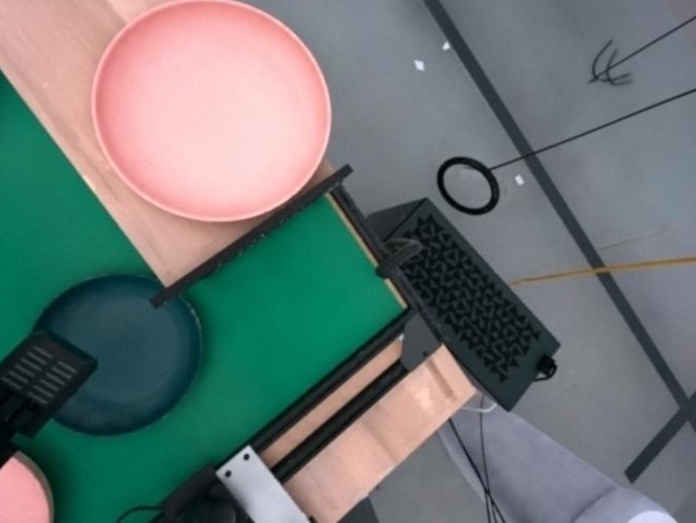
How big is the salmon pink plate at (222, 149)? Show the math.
True size ≈ 19.9 cm
Opposite edges: (161, 208), (260, 10)
Apparent size = sqrt((260 - 161)^2 + (208 - 10)^2) = 221 px
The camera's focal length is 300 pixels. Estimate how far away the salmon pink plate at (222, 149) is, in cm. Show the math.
Depth = focal length * true size / apparent size = 300 * 19.9 / 221 = 27.0 cm
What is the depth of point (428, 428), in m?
0.48
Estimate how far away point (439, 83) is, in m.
1.35
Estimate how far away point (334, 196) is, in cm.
44.6
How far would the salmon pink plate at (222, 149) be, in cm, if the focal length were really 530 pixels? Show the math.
Depth = focal length * true size / apparent size = 530 * 19.9 / 221 = 47.7 cm
